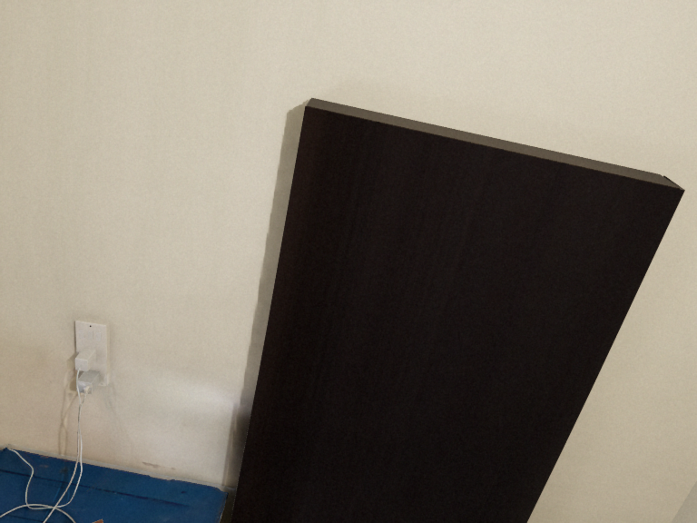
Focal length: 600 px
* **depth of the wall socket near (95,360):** 1.73 m.
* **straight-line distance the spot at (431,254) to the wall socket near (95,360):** 1.01 m.
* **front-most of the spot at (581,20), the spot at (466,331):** The spot at (581,20).
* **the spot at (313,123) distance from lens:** 1.33 m.
